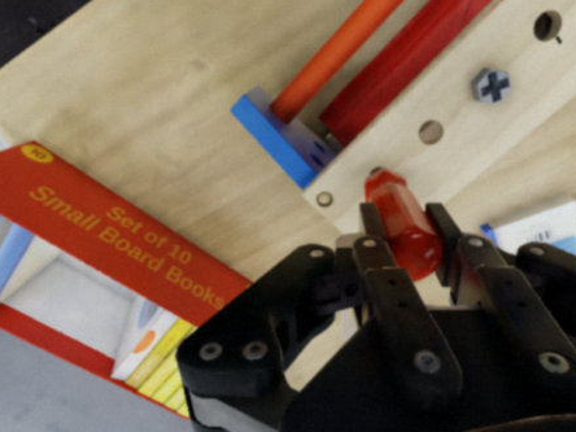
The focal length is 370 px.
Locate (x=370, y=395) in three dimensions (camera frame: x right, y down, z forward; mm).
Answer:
(17, 35, 72)

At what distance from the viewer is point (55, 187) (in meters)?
0.341

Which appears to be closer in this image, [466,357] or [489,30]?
[466,357]

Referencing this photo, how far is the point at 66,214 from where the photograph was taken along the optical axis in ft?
1.072

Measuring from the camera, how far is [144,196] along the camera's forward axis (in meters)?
0.383

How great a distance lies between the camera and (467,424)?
0.064 m

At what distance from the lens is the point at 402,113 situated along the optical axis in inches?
8.20

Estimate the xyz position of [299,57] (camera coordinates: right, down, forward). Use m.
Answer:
(0.011, -0.133, 0.313)

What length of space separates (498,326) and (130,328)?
37.4 cm

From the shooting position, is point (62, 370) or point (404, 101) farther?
point (62, 370)

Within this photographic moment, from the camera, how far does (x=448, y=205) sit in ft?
1.162

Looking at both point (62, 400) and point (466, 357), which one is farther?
point (62, 400)

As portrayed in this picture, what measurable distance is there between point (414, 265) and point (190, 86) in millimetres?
269

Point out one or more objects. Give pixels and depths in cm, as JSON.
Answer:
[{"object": "grey bolt", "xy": [487, 79], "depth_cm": 18.7}, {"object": "long colourful box", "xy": [36, 183], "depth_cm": 33.2}]

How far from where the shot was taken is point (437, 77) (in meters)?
0.198

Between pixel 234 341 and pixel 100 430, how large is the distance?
1.035 m

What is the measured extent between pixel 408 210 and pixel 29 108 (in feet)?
1.168

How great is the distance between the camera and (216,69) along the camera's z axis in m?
0.325
